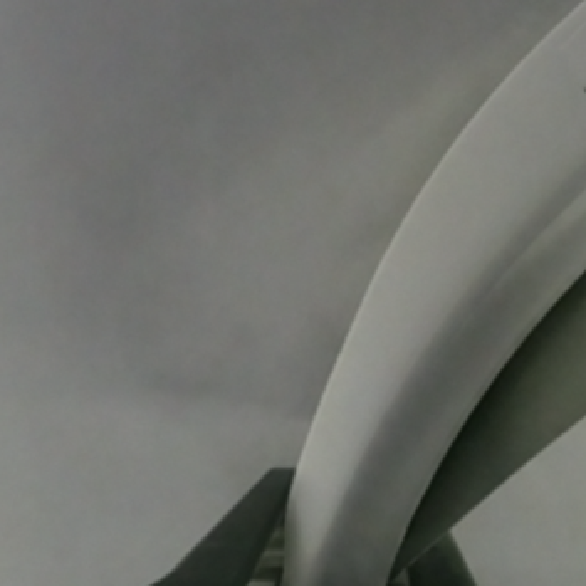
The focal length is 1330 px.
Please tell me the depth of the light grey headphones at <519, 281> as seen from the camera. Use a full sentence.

The depth at the light grey headphones at <519, 281> is 3.6 inches.

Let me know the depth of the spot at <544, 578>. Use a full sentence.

The camera is separated from the spot at <544, 578> by 7.0 inches.

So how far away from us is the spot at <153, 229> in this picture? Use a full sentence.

The depth at the spot at <153, 229> is 6.1 inches.

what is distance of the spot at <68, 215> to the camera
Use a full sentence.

The camera sees the spot at <68, 215> at a depth of 6.1 inches.

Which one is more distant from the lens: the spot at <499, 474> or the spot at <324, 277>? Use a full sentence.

Depth comparison of the spot at <499, 474> and the spot at <324, 277>: the farther is the spot at <324, 277>.

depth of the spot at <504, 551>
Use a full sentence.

The estimated depth of the spot at <504, 551> from the camera is 6.9 inches.

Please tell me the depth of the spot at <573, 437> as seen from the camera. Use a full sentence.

Looking through the camera, the spot at <573, 437> is about 6.6 inches away.

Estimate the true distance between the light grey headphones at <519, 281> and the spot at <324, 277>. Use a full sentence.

The light grey headphones at <519, 281> and the spot at <324, 277> are 2.7 inches apart.

